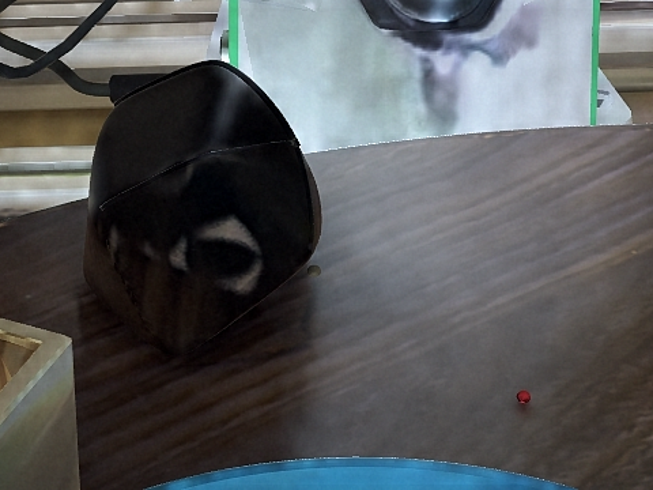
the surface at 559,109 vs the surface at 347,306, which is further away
the surface at 559,109

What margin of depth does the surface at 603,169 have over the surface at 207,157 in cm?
9.4 cm

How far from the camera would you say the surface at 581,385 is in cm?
59.8 cm

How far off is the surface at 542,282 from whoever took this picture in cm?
63.3 cm

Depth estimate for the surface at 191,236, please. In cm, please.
59.0 cm

